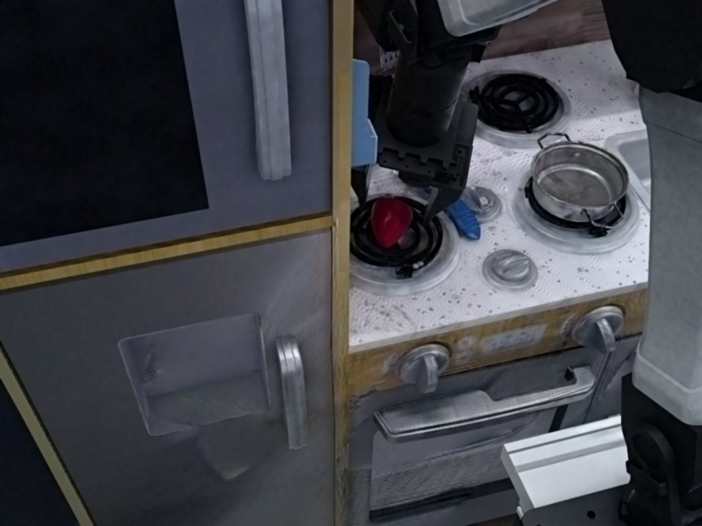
**Question:** distance from camera to the silver metal pot @ [589, 184]? Answer in centimetres. Use a full sentence.
**Answer:** Along the camera's viewing axis, the silver metal pot @ [589, 184] is 88.8 cm out.

**Question:** Length of the straight line joining the surface at [491, 296] and the stove knob @ [505, 263]? Answer in centimetres. Use a full sentence.
**Answer:** The estimated distance from the stove knob @ [505, 263] to the surface at [491, 296] is 3.5 cm.

**Question:** For the surface at [450, 436] and the blue fork @ [470, 229], whose distance to the camera is larger? Use a full sentence.
**Answer:** Between the surface at [450, 436] and the blue fork @ [470, 229], the more distant from the lens is the surface at [450, 436].

**Question:** Which is nearer to the camera, would you say: the stove knob @ [505, 263] or the surface at [54, 226]? Use a full sentence.
**Answer:** Comparing how far the stove knob @ [505, 263] and the surface at [54, 226] are from the camera, the nearer is the surface at [54, 226].

**Question:** Which is nearer to us in this shot, the surface at [689, 142] or the panel knob @ [596, 329]? Use a full sentence.
**Answer:** Of the surface at [689, 142] and the panel knob @ [596, 329], the camera is closer to the surface at [689, 142].

**Question:** Need to know if the surface at [491, 296] is further from the camera than the surface at [57, 92].
**Answer:** yes

**Question:** In the actual world, the blue fork @ [470, 229] is how far from the panel knob @ [596, 329]? Answer in centimetres. Use a full sentence.
**Answer:** The segment joining the blue fork @ [470, 229] and the panel knob @ [596, 329] has a length of 16.3 cm.

